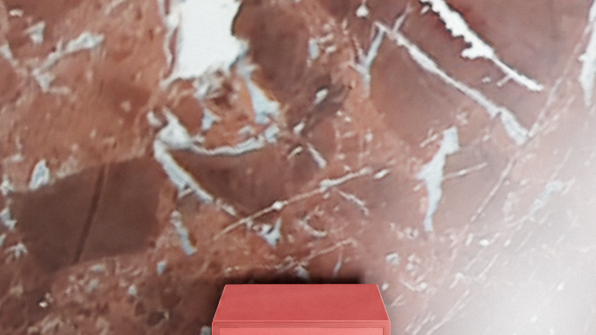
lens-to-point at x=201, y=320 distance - 134 mm.
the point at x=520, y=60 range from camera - 125 mm.
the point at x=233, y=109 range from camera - 127 mm.
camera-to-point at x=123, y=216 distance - 131 mm.
